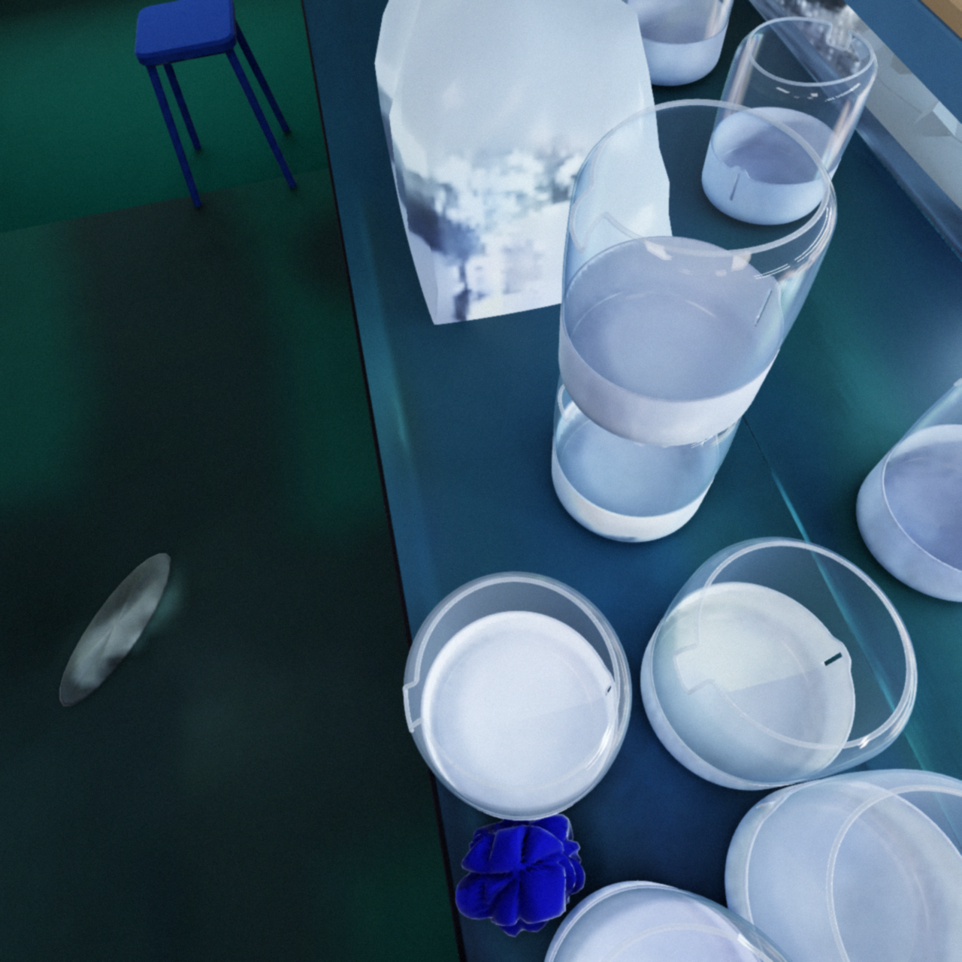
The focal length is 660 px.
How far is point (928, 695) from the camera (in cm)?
63.2
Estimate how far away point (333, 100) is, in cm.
116.5
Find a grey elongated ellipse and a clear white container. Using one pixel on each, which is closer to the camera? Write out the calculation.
Grey elongated ellipse: at (138, 594), depth ≈ 152.5 cm
Clear white container: at (546, 721), depth ≈ 63.7 cm
Compare the depths: 63.7 < 152.5
Answer: clear white container
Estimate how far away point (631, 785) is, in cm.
61.2
